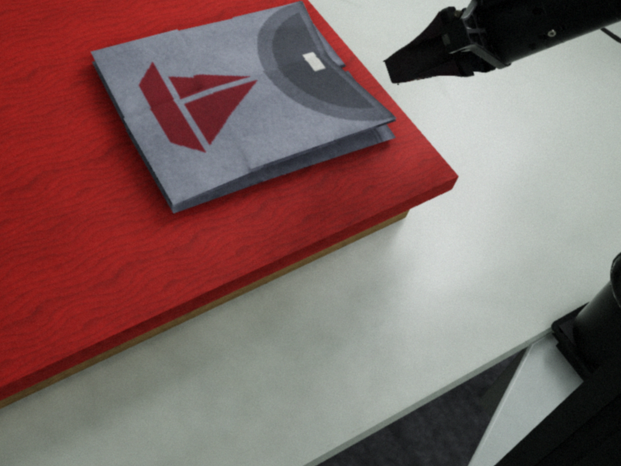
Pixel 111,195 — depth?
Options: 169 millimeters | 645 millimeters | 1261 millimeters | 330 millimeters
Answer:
645 millimeters
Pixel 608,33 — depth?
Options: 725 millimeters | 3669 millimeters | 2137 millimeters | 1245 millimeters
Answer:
725 millimeters
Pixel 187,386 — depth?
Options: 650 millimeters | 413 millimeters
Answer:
650 millimeters
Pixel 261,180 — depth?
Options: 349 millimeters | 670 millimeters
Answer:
670 millimeters
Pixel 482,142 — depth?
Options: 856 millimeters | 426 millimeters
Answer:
856 millimeters
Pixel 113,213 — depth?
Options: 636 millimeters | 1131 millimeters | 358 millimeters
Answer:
636 millimeters
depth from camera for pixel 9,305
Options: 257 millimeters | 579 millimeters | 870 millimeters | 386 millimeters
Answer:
579 millimeters
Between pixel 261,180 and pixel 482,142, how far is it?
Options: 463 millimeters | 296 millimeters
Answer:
296 millimeters
